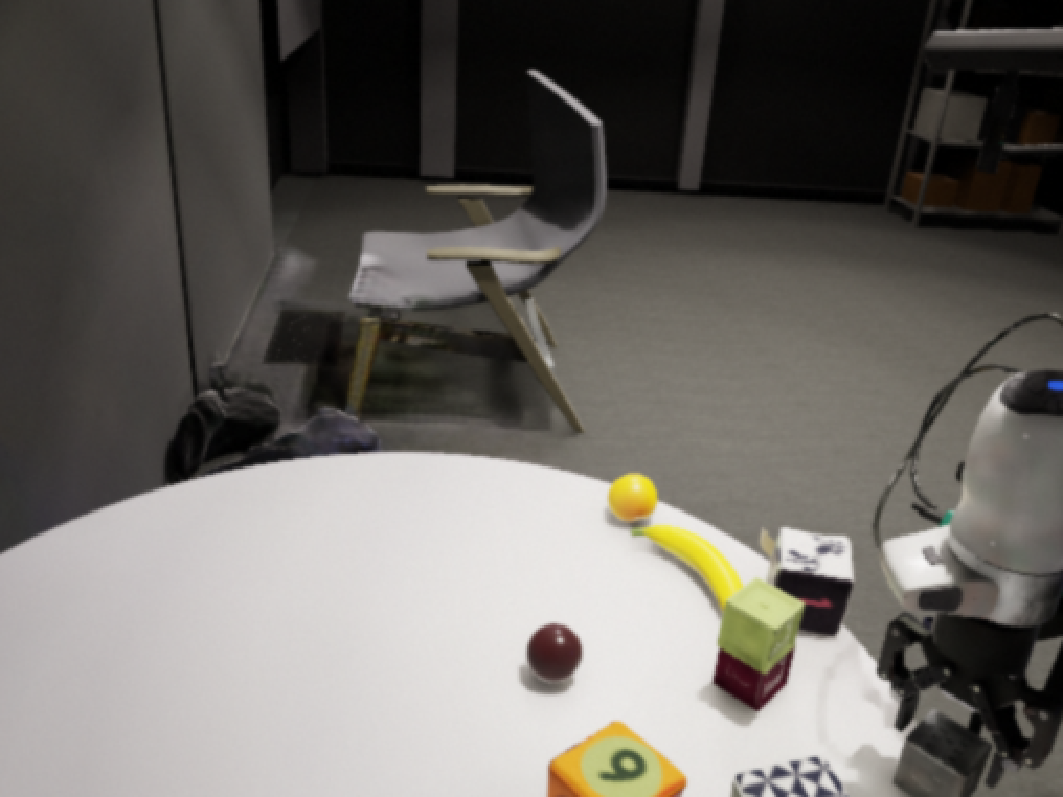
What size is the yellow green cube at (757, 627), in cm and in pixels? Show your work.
Real size ≈ 7.3 cm
Opposite edges: (740, 659), (779, 590)
Size in the image = sqrt((779 - 740)^2 + (659 - 590)^2) = 79 px
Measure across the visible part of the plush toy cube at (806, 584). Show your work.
Real size ≈ 10.3 cm
Opposite edges: (806, 533), (806, 631)
Size in the image = 631 - 533 = 98 px
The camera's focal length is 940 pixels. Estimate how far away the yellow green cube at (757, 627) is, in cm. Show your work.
Distance = focal length * real size / size in the image = 940 * 7.3 / 79 = 86.9 cm
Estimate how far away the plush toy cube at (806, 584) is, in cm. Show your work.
Distance = focal length * real size / size in the image = 940 * 10.3 / 98 = 98.8 cm
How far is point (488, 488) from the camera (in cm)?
119.8
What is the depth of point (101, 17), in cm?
186.0
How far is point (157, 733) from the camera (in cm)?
80.3
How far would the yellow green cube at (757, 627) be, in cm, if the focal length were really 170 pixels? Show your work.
Distance = focal length * real size / size in the image = 170 * 7.3 / 79 = 15.7 cm
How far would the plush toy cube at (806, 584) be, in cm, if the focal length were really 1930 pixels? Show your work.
Distance = focal length * real size / size in the image = 1930 * 10.3 / 98 = 202.8 cm
